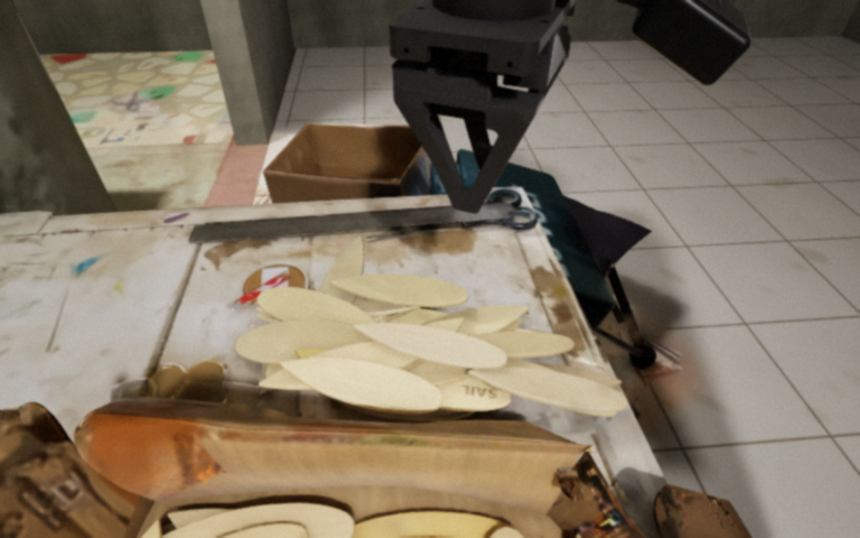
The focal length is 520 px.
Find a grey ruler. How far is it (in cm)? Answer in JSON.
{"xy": [204, 230], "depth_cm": 51.5}
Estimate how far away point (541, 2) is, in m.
0.226
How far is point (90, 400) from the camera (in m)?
0.366
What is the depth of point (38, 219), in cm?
53.1
